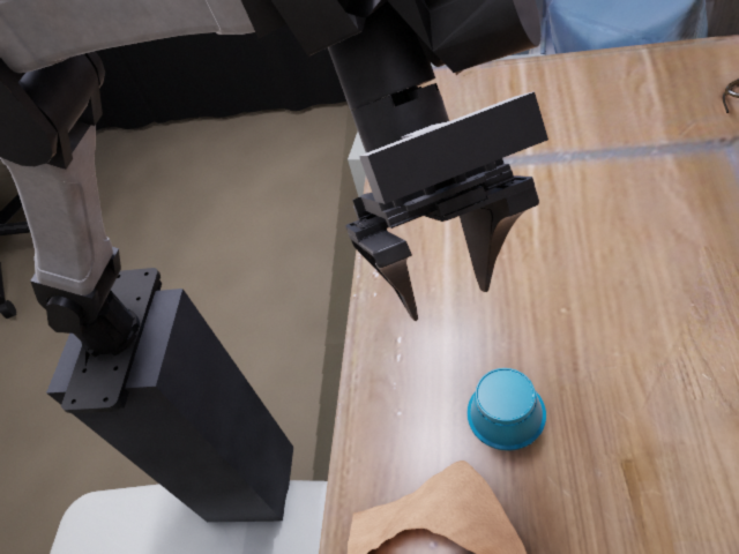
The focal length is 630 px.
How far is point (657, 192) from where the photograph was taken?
75.3cm

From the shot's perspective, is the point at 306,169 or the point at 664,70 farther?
the point at 306,169

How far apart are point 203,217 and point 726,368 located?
184.0 cm

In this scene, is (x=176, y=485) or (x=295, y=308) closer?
(x=176, y=485)

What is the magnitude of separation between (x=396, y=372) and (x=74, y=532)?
82.9cm

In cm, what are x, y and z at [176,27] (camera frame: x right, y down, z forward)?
(-11.4, -14.7, 37.3)

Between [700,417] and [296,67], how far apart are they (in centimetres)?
200.2

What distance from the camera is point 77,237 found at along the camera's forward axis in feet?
1.882

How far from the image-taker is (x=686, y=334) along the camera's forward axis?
0.633 meters

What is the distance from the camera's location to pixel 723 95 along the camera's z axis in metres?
0.827

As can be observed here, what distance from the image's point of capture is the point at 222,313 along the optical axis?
1.894 m

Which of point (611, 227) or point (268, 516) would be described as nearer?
point (611, 227)

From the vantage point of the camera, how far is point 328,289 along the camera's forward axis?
1873 mm

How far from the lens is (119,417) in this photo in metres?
0.791

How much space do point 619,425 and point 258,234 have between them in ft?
5.319

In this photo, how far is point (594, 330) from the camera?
2.151ft

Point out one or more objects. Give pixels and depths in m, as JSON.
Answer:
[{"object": "crumpled brown strip", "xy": [467, 493], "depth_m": 0.571}, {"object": "blue cup", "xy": [506, 403], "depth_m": 0.580}]

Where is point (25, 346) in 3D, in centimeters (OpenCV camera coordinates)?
(-106.7, 21.7, 196.3)
